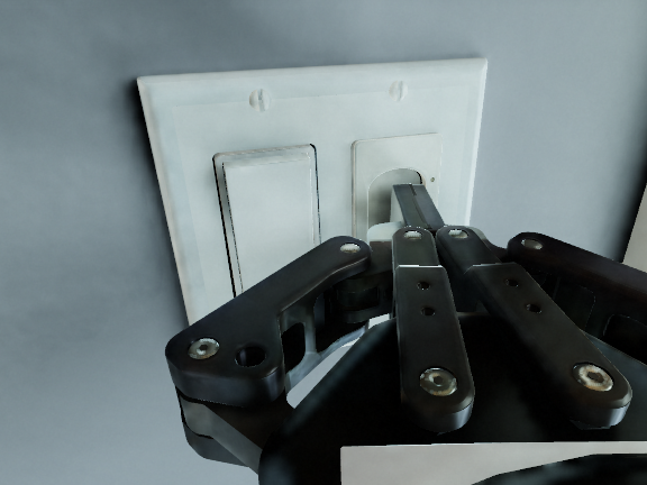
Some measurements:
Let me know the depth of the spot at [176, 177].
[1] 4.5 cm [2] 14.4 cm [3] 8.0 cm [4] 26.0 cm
2
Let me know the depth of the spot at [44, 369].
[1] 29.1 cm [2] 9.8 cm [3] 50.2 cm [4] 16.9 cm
4
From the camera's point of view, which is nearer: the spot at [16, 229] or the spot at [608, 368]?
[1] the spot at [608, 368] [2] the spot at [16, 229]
1
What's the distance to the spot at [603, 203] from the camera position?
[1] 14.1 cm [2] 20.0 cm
2
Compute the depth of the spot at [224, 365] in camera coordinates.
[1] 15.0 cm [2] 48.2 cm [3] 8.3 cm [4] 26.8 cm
3
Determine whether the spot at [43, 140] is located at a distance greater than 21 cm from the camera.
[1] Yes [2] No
2
